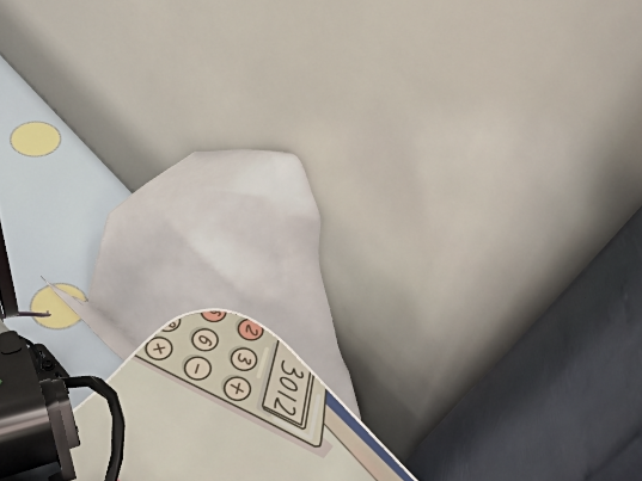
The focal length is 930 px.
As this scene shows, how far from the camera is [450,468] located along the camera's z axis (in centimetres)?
96.3

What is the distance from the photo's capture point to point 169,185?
1.066 meters

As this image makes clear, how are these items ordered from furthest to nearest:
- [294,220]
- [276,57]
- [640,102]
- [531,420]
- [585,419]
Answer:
[294,220], [276,57], [531,420], [585,419], [640,102]

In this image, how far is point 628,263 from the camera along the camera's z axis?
667 mm

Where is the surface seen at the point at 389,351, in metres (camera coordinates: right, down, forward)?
(0.075, 0.122, 1.021)

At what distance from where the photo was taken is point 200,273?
3.437 ft

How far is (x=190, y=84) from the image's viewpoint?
106.8cm

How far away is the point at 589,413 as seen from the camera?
682mm

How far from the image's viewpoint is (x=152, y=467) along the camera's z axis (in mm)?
781

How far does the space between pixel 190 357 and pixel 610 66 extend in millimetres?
446

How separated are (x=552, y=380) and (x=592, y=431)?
9.3cm

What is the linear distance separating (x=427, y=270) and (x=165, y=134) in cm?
43.8

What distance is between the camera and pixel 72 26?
4.032 feet

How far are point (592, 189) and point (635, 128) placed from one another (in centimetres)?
6.9

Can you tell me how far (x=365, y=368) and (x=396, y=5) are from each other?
46.7cm

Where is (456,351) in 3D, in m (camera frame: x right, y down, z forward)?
(0.134, 0.110, 0.926)

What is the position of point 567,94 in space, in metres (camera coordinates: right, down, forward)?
(0.178, -0.105, 0.669)

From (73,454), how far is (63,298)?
432 millimetres

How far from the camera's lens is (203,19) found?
0.983 metres

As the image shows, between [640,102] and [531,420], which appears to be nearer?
[640,102]

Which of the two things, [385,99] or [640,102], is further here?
[385,99]

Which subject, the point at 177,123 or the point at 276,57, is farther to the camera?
the point at 177,123

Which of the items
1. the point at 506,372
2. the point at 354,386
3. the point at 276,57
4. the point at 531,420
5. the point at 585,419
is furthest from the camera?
the point at 354,386
